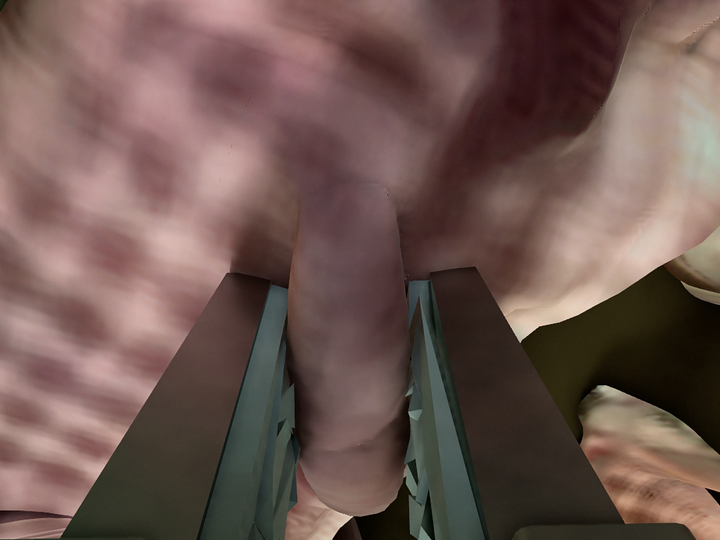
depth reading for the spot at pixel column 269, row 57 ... 2.5 in
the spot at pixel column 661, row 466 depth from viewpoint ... 8.2 in
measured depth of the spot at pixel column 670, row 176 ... 2.8 in
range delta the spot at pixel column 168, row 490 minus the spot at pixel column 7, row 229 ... -1.4 in
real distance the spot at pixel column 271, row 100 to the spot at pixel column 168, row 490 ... 1.4 in
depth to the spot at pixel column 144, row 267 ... 2.9 in
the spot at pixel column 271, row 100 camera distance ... 2.4 in
